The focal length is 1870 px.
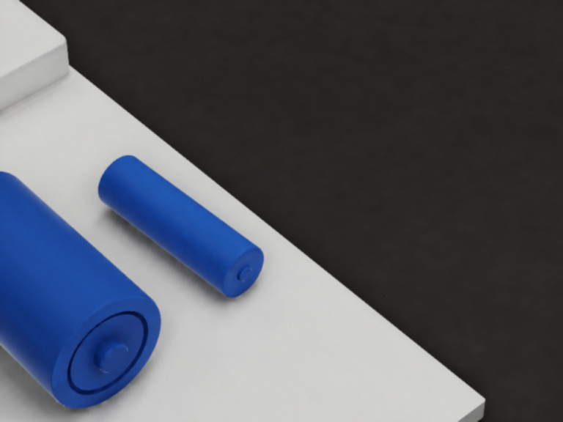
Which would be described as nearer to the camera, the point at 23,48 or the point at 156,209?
the point at 156,209

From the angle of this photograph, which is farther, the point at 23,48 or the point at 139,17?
the point at 139,17

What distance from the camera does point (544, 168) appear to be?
0.535 meters

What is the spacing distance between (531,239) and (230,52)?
116 mm

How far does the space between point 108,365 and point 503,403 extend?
0.331 feet

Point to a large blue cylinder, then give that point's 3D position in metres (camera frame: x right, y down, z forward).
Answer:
(102, 344), at (-0.043, 0.032, 0.449)

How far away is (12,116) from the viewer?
1.764 ft

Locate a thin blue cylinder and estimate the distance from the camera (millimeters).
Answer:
(127,195), 496 millimeters

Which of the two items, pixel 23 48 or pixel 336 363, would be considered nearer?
pixel 336 363

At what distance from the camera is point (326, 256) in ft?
1.672

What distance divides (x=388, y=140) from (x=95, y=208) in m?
0.090

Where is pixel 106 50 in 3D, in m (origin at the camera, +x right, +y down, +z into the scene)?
(-0.053, -0.049, 0.572)

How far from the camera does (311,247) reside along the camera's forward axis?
0.512 meters

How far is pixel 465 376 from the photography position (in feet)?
1.573

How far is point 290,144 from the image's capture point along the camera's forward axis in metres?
0.541

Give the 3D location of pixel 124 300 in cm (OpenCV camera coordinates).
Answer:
(-3.7, 2.1, 44.5)

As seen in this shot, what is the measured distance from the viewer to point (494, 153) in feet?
1.768

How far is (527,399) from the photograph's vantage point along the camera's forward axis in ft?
1.556
